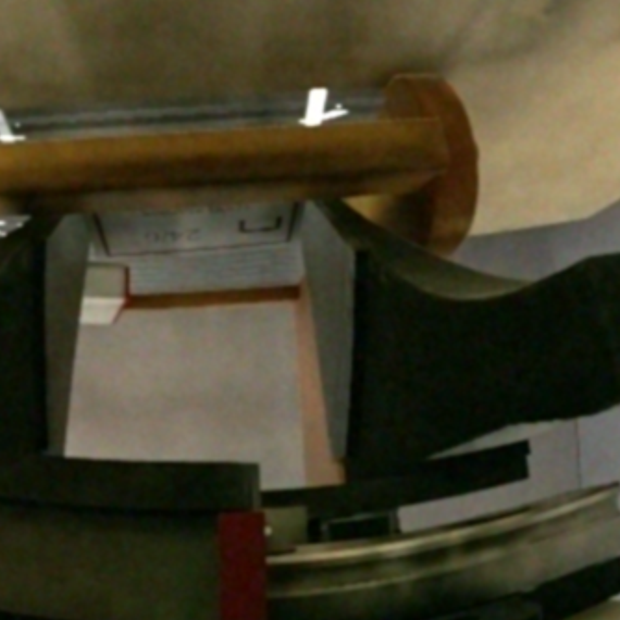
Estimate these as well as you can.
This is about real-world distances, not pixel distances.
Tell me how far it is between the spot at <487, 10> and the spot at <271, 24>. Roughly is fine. Around 0.05m.
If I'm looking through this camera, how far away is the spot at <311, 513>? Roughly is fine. About 0.08m from the camera.
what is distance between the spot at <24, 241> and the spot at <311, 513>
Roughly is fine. It's about 0.07m.
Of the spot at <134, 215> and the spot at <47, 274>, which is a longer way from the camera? The more distant is the spot at <134, 215>.
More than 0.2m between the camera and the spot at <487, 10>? No
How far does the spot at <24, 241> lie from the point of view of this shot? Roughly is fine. 0.09m from the camera.
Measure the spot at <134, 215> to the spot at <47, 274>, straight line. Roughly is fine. Best guess: 0.03m.
